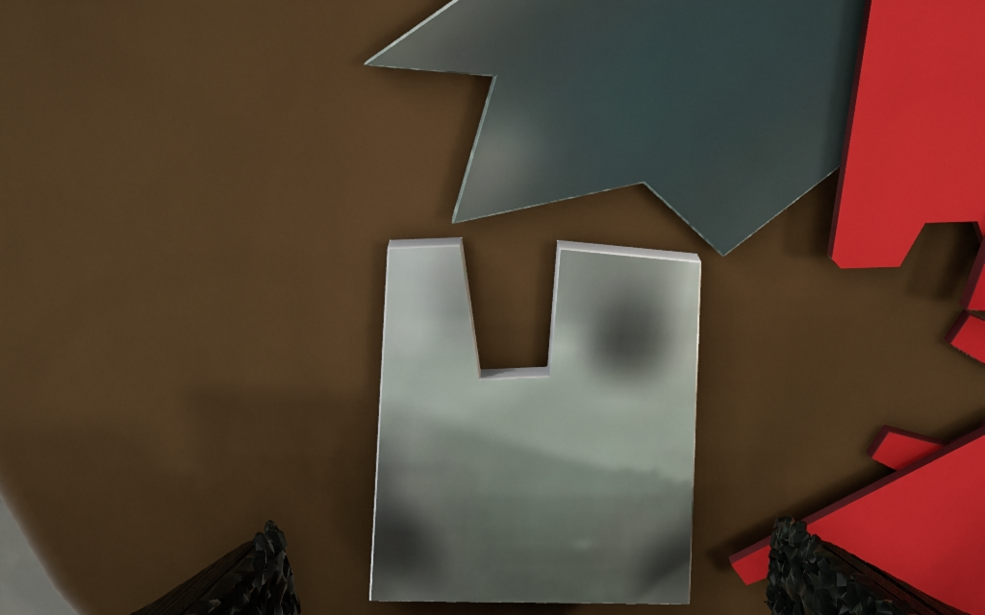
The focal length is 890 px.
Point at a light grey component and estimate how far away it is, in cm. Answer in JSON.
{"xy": [577, 511], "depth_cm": 14.8}
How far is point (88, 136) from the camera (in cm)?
12.5
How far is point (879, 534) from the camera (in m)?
0.15
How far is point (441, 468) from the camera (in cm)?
14.4
